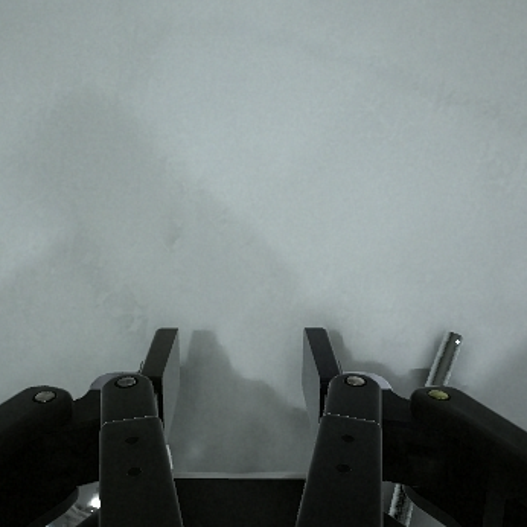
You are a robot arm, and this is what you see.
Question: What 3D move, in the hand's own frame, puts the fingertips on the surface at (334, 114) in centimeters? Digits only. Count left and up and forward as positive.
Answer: (-4.1, +7.7, +8.2)

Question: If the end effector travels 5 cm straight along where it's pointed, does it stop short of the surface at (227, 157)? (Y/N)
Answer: Y

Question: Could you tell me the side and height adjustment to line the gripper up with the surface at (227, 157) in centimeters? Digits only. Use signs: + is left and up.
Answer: (+0.7, +5.9)

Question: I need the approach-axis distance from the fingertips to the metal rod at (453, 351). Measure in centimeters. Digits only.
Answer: 1.6

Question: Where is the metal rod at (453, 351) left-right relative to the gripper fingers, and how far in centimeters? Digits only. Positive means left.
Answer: -7.6

